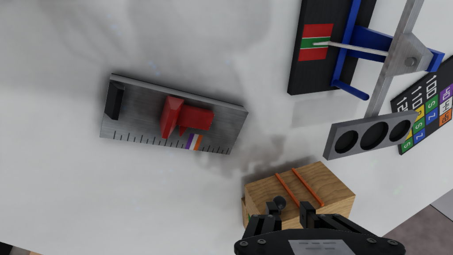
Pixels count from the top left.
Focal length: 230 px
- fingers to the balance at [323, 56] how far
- ~5.6 inches.
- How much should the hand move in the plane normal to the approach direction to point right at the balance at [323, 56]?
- Right by 1.5 inches, up by 5.3 inches.
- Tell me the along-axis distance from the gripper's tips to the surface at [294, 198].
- ~1.4 inches.
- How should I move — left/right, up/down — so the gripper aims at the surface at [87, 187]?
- Left by 7.0 inches, up by 0.6 inches.
